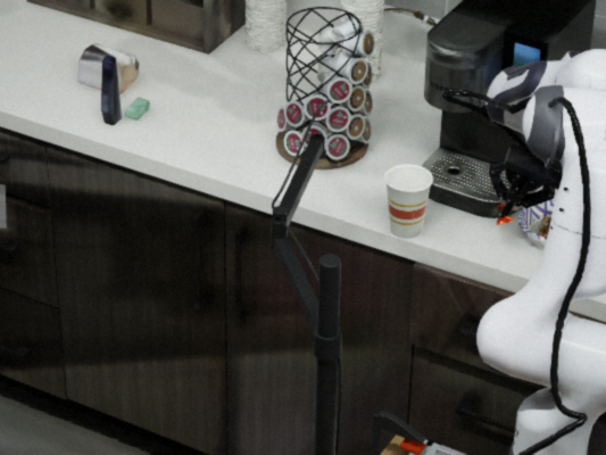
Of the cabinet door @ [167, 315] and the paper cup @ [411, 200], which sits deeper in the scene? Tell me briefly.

The cabinet door is further.

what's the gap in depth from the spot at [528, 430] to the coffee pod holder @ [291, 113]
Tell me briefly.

Roughly 0.77 metres farther from the camera.

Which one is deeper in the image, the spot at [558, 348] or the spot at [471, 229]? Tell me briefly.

That's the spot at [471, 229].

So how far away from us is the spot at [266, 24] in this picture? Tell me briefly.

That's 3.77 metres.

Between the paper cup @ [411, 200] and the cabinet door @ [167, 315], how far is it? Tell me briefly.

Around 0.72 metres, point to point.

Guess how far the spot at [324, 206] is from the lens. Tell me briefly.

Looks like 3.34 metres.

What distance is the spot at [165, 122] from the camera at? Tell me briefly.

It's about 3.57 metres away.

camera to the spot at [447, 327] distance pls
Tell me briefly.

Maybe 3.30 metres.

